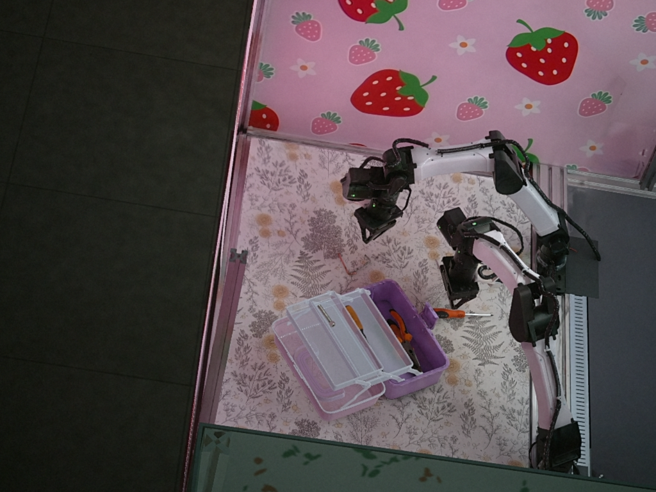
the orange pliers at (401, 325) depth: 14.0 feet.
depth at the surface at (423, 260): 14.6 feet.
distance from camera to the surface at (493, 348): 14.2 feet.
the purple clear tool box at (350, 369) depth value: 13.4 feet.
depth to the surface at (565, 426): 13.2 feet.
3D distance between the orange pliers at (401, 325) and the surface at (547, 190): 2.0 feet.
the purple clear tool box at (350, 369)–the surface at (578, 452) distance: 1.7 feet.
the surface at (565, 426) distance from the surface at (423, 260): 2.1 feet.
